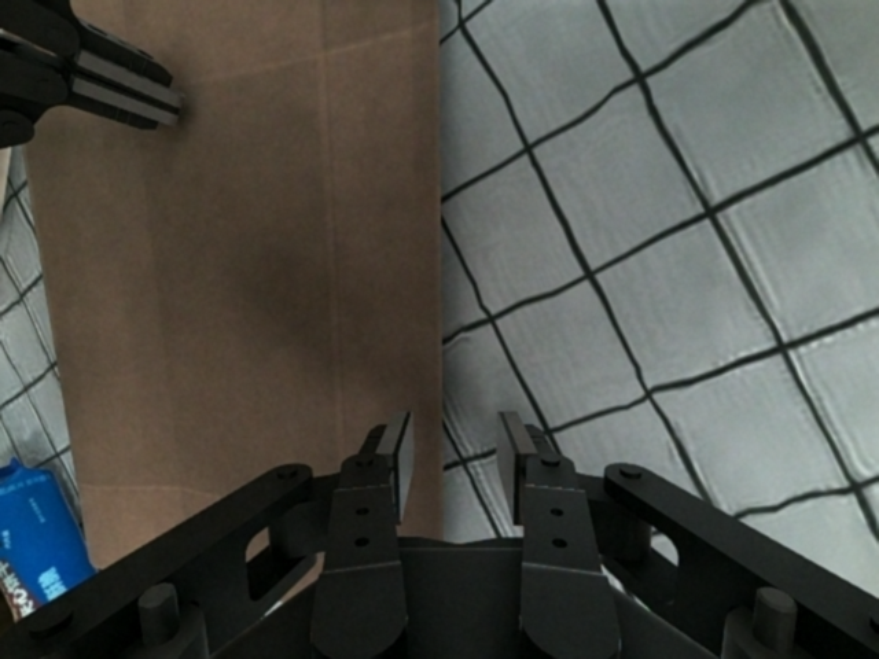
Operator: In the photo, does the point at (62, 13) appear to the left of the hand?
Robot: yep
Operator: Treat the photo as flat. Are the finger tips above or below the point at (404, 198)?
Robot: below
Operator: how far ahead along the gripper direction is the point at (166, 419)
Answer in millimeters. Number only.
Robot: 67
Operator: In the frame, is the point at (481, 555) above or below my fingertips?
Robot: below
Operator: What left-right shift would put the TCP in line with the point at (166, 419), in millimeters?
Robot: 151 left
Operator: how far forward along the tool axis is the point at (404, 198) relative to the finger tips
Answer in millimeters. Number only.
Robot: 19
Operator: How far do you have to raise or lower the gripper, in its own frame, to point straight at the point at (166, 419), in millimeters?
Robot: 19 down
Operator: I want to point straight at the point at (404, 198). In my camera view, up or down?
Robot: up
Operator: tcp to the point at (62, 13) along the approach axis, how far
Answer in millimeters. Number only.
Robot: 13
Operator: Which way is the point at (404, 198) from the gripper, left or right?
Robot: left
